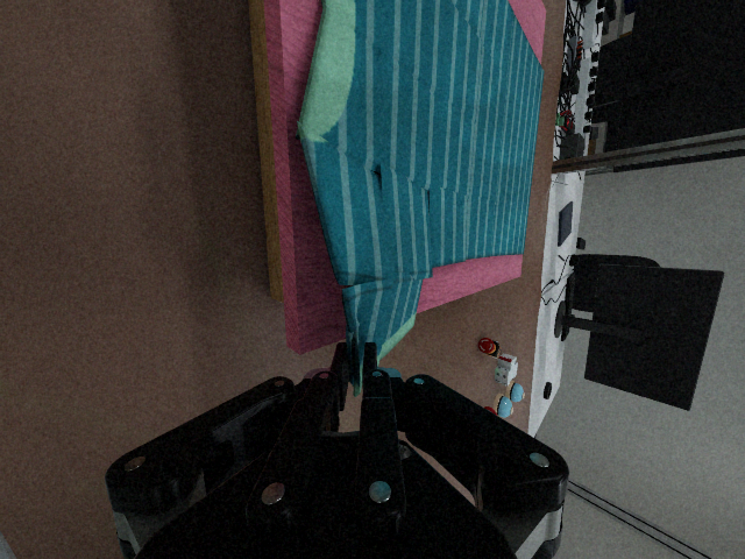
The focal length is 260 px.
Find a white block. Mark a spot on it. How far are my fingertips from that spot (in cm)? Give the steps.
Where the fingertips would meet: pixel (357, 358), depth ≈ 16.3 cm
White block: pixel (505, 372), depth ≈ 71.7 cm
Forward = object depth − fingertip depth = 71.7 − 16.3 = 55.4 cm
Right of the fingertips ≈ 38.1 cm
Down from the fingertips ≈ 20.9 cm
Distance = √(forward² + right² + down²) = √(55.4² + 38.1² + 20.9²) = 70.4 cm
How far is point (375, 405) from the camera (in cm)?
8.9
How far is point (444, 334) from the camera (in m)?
0.506
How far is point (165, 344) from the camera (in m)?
0.200
